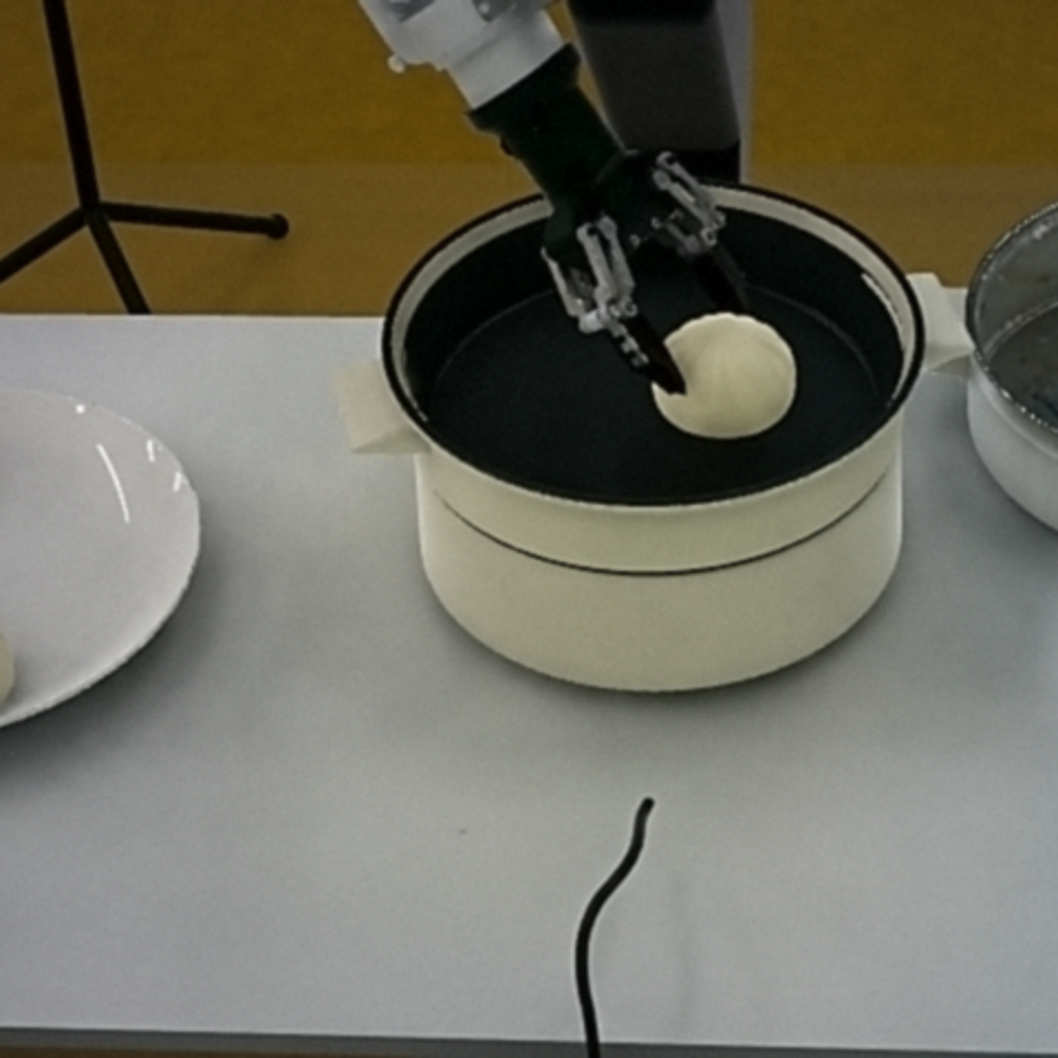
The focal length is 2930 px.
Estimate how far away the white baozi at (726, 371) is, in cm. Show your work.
Real size ≈ 6.6 cm
Edges: (713, 436), (739, 317)
Size in the image = √((739 − 713)² + (436 − 317)²) = 122 px
Distance from the camera = focal length × real size ÷ size in the image = 2930 × 6.6 ÷ 122 = 158.5 cm
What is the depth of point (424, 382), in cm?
166.6
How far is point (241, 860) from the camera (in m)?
1.534
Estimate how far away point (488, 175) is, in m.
3.356
